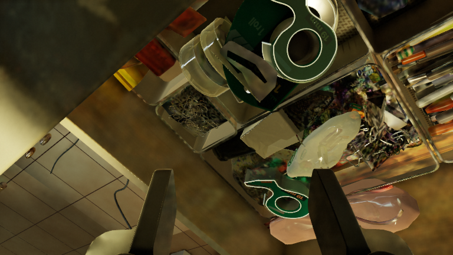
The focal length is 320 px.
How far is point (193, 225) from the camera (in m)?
0.347
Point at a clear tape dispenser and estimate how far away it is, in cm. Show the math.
Position in the image: (216, 32)
Edge pixels: (206, 27), (267, 94)
Size in pixels = √((267 - 206)² + (94 - 27)²) = 91 px
Actual size ≈ 8.6 cm
Distance from the camera = focal length · actual size / size in pixels = 320 · 8.6 / 91 = 30.2 cm
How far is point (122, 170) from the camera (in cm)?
31.2
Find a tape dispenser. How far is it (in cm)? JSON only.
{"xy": [275, 177], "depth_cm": 37.0}
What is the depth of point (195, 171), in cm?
38.4
